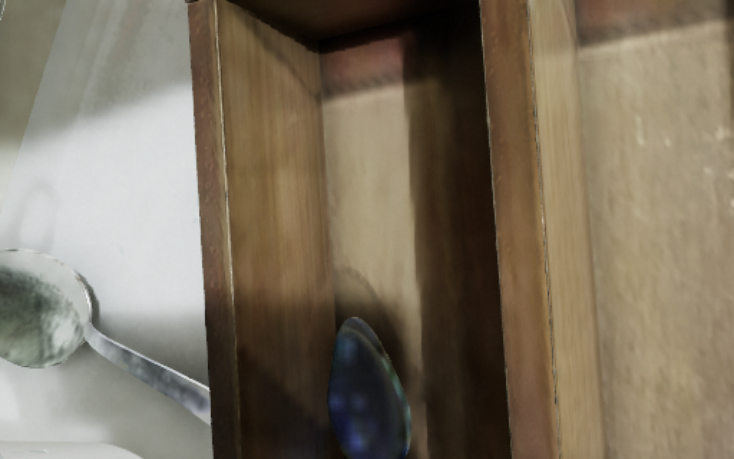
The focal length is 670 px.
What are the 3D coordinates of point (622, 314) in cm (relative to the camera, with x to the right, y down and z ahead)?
(5.7, 1.9, 15.0)

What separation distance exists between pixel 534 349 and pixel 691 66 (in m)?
0.073

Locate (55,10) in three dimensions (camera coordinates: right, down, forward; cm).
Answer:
(-11.2, -7.9, 24.3)

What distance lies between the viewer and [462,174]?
168mm

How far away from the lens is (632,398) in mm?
149

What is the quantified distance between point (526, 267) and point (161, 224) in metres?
0.147

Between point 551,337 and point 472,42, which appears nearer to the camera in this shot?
point 551,337

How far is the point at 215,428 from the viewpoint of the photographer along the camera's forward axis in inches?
5.97

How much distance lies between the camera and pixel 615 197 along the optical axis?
15.1 cm

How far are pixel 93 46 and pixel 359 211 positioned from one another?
0.408 ft

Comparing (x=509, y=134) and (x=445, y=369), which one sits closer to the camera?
(x=509, y=134)

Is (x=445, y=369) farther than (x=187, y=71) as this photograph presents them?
No

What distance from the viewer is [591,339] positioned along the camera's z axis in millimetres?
144

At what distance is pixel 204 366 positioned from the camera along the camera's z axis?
0.218 m

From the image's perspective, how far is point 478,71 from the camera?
0.166 meters

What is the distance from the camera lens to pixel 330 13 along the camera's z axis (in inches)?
6.63
